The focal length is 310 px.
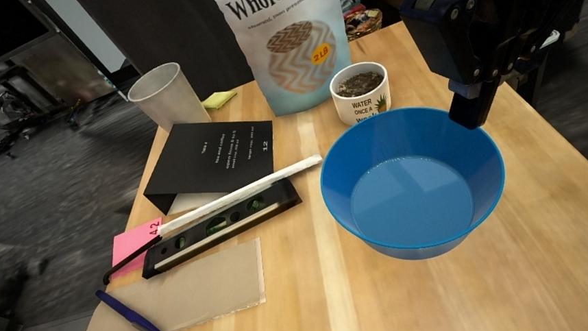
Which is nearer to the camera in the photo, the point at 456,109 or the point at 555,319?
the point at 456,109

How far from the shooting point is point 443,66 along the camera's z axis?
174 millimetres

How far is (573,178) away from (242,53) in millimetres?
784

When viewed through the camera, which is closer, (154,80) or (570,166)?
(570,166)

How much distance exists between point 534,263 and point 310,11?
0.37 m

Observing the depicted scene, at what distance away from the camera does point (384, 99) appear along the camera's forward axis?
0.42 m

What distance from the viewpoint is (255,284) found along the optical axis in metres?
0.35

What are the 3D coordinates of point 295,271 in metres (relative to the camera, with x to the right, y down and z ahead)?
(0.001, 0.117, 0.347)

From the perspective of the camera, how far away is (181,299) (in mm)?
375

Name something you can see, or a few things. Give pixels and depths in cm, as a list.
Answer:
- dark blue pen (114, 303): 39.6 cm
- black spirit level (212, 228): 41.3 cm
- long white stick (187, 219): 42.3 cm
- flat brown rectangle (172, 299): 37.9 cm
- small white container (366, 107): 42.1 cm
- translucent cup (163, 102): 51.1 cm

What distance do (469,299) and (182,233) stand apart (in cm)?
34.1

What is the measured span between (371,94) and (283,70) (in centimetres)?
13.4

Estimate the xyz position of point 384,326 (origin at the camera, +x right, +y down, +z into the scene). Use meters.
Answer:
(0.082, 0.145, 0.281)

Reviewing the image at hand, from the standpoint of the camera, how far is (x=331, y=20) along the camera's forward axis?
0.44 meters

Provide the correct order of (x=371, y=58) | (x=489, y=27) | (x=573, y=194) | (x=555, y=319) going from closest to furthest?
(x=489, y=27)
(x=555, y=319)
(x=573, y=194)
(x=371, y=58)

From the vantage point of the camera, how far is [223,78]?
913mm

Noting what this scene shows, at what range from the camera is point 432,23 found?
0.14 metres

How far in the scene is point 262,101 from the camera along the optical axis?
23.27 inches
